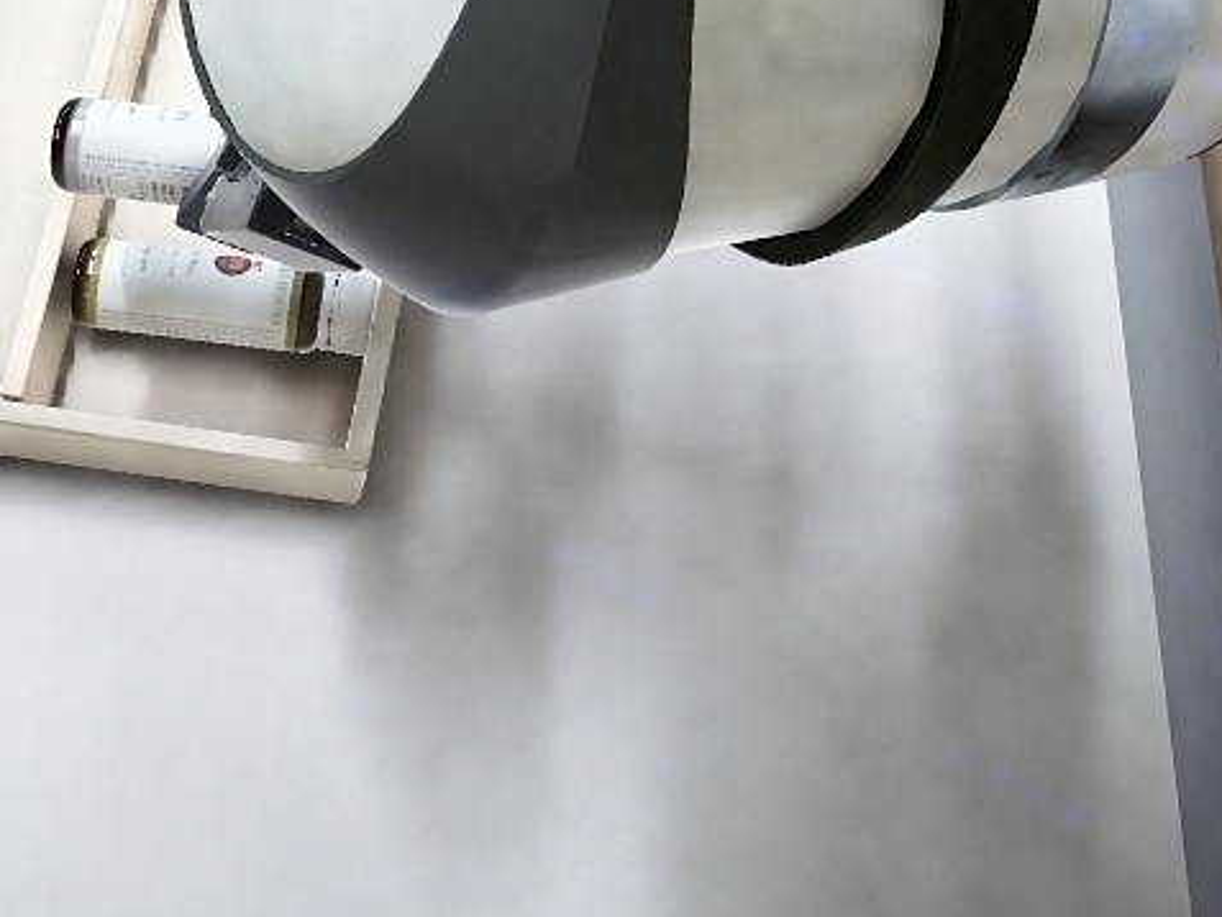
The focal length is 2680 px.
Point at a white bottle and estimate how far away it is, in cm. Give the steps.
Pixel: (98, 131)
Edge pixels: (128, 199), (140, 105)
Apparent size = √((140 − 128)² + (199 − 105)²) = 95 px
True size ≈ 2.3 cm
Depth = focal length × true size ÷ apparent size = 2680 × 2.3 ÷ 95 = 64.9 cm
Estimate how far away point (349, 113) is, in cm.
34.5
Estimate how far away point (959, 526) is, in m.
0.74
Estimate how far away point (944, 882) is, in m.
0.68
